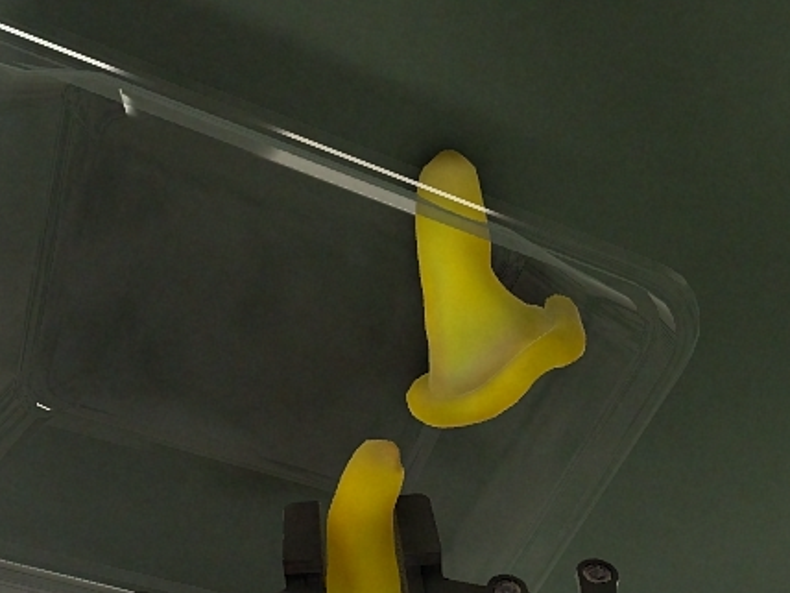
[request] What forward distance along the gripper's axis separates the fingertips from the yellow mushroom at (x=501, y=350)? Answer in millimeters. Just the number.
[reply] 22
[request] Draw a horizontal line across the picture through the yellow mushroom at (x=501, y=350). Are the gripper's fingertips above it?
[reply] No
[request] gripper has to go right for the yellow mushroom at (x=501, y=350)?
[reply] Yes
